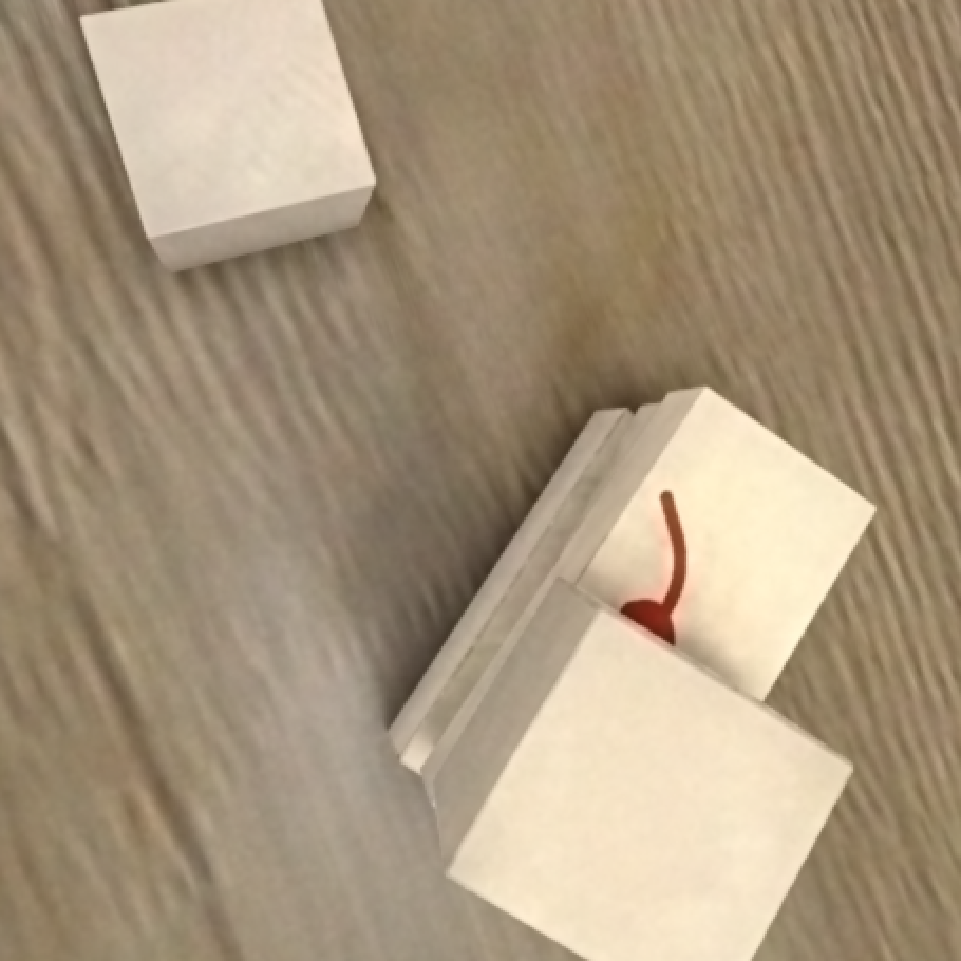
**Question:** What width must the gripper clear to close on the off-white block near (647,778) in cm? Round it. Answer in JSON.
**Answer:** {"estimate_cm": 4}

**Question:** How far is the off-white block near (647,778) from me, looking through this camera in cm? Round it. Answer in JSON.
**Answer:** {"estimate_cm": 10}

